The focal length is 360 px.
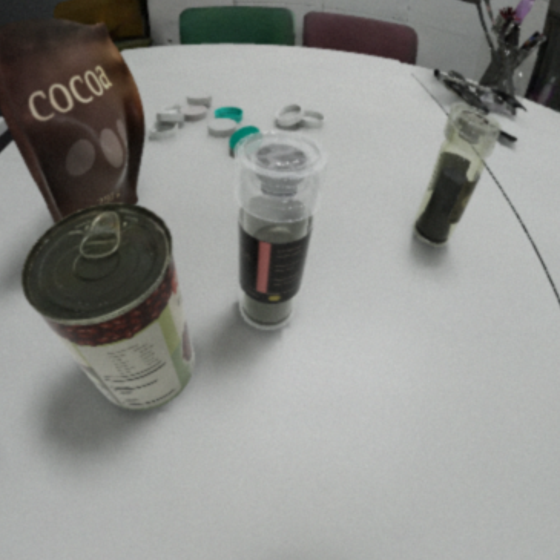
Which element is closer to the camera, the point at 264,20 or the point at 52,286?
the point at 52,286

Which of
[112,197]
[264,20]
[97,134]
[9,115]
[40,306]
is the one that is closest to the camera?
[40,306]

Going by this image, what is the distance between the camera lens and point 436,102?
24.29 inches

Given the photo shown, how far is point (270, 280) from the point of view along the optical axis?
0.690ft

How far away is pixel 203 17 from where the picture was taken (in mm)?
1126

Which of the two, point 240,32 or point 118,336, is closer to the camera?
point 118,336

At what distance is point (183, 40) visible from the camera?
1177 mm

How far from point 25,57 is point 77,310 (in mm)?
209

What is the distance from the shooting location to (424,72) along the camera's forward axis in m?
0.750

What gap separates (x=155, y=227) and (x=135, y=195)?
0.676ft

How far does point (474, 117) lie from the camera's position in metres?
0.247

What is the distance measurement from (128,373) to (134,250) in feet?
0.208

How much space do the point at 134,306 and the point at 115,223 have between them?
55mm

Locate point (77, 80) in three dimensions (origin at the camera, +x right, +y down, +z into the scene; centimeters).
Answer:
(-15.7, -16.4, 22.1)

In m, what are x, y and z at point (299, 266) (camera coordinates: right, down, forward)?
(0.012, -0.008, 0.212)

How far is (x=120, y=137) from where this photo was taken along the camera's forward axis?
261 millimetres

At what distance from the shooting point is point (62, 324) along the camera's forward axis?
0.125 meters

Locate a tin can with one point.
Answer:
(105, 309)

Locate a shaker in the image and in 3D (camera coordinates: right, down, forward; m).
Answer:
[276,198], at (-0.001, -0.037, 0.162)

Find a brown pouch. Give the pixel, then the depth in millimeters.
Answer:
[97,148], 247 millimeters
